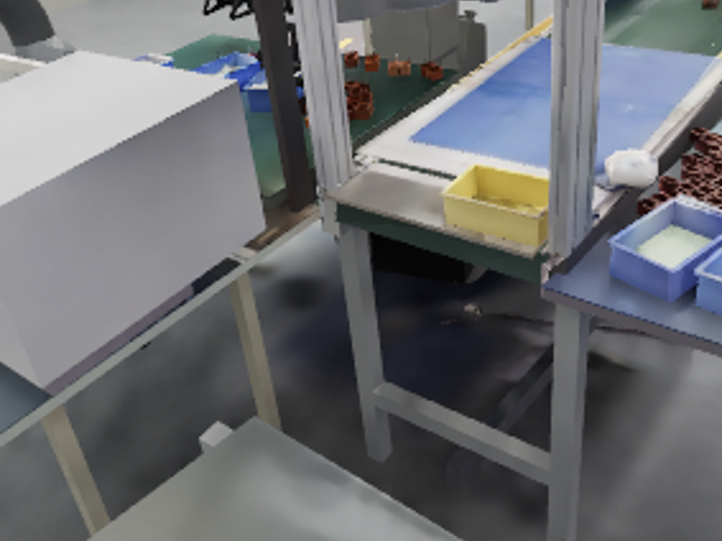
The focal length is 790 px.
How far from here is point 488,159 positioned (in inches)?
54.55

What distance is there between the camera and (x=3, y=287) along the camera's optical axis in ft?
2.924

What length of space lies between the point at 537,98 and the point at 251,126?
0.578m

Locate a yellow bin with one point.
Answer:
(508, 202)

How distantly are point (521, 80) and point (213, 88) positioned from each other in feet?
2.578

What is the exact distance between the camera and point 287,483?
2.944 ft

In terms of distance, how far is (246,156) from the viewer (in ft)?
3.796

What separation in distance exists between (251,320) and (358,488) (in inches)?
27.11

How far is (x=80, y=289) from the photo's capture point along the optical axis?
98.1 centimetres

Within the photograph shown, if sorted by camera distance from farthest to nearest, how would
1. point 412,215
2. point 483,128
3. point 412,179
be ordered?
point 483,128 > point 412,179 > point 412,215

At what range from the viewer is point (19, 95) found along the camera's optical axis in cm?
115.2

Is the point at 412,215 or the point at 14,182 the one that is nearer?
the point at 14,182

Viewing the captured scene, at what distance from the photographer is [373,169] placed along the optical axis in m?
1.422

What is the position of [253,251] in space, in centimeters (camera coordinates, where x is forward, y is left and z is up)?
(131.9, 18.1, 3.3)

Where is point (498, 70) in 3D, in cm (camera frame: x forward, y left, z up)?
(170.3, -29.3, 43.0)

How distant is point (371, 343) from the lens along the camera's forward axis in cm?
162.2

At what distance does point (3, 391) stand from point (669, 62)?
4.549 ft

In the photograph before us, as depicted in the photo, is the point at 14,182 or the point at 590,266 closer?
the point at 14,182

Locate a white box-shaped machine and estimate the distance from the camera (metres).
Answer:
[88,159], 0.934 metres
